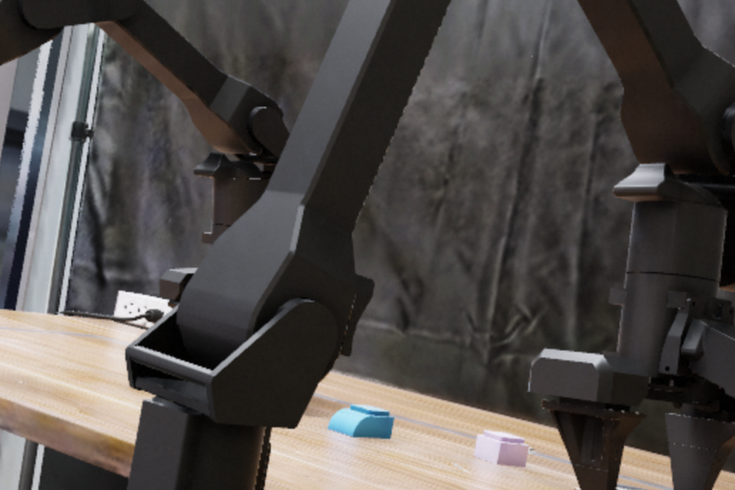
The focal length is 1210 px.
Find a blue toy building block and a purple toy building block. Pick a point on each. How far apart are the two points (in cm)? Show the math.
Blue toy building block: pixel (368, 425), depth ≈ 103.7 cm
Purple toy building block: pixel (509, 455), depth ≈ 102.0 cm
Offset in the image plane ≈ 12.0 cm
Depth offset = 103.7 - 102.0 = 1.7 cm
Straight-line distance = √(offset in the image plane² + depth offset²) = √(12.0² + 1.7²) = 12.1 cm
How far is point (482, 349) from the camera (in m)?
1.481
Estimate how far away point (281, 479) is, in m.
0.773
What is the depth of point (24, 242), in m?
3.102
